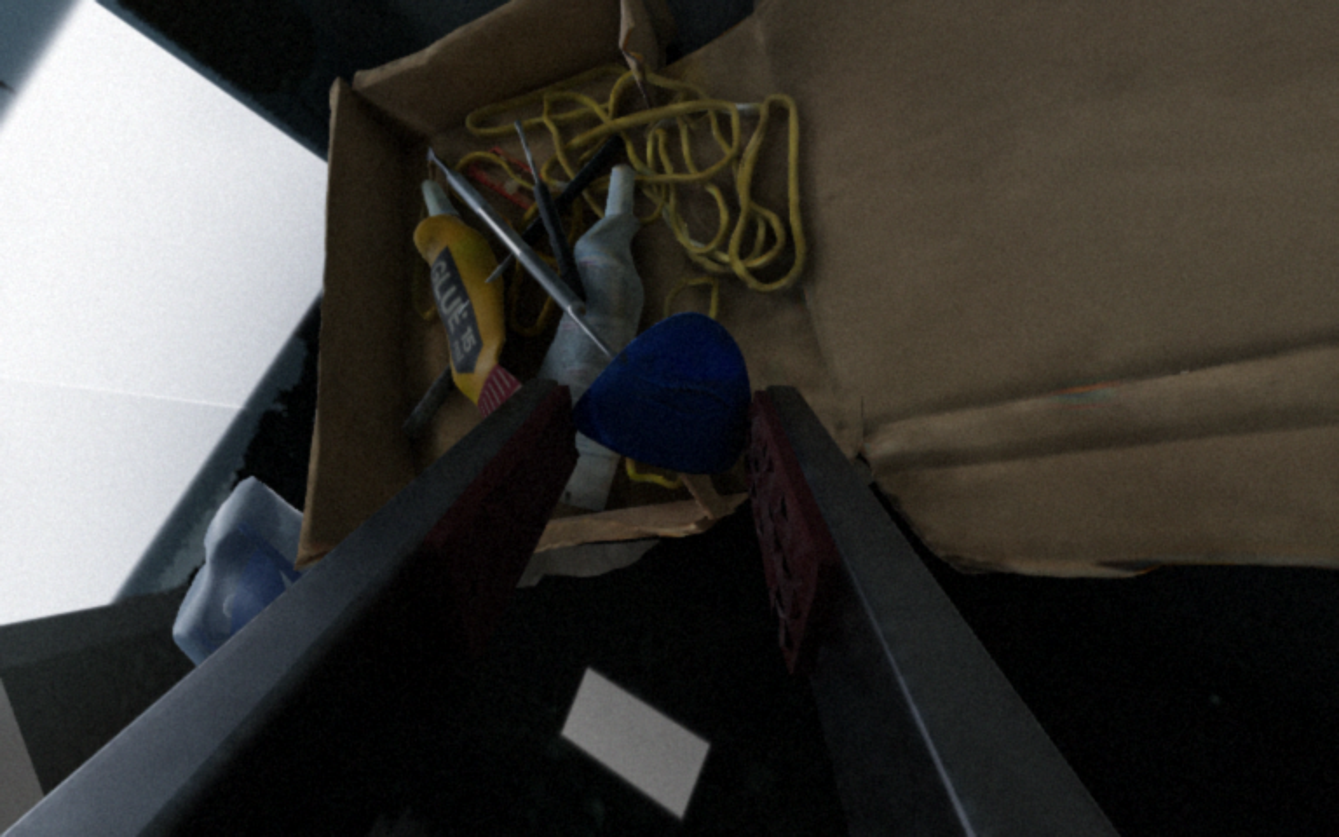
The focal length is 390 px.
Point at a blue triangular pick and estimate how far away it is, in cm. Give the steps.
Pixel: (656, 387)
Opposite edges: (641, 461), (712, 319)
Span in the image = √((712 - 641)² + (461 - 319)²) = 159 px
Physical span ≈ 2.9 cm
Distance = focal length · physical span / span in the image = 390 · 2.9 / 159 = 7.1 cm
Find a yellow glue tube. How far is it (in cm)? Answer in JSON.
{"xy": [475, 344], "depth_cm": 12.1}
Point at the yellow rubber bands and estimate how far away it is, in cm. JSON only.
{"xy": [745, 215], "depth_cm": 11.9}
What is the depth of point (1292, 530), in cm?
6.7
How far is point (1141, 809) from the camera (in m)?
0.088
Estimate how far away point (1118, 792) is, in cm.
9.0
